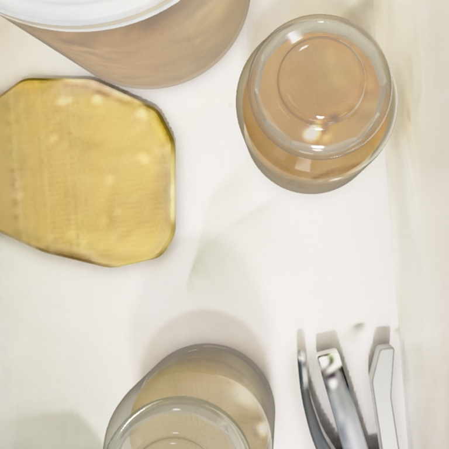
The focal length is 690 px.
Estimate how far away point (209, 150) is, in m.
0.420
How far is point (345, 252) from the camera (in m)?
0.420
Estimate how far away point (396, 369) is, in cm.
41.9
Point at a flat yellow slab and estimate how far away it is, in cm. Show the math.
Position in the image: (62, 204)
Edge pixels: (87, 79), (87, 263)
Size in pixels = 263 - 79 = 184 px
Actual size ~ 10.9 cm
Depth = focal length * actual size / size in pixels = 690 * 10.9 / 184 = 40.9 cm
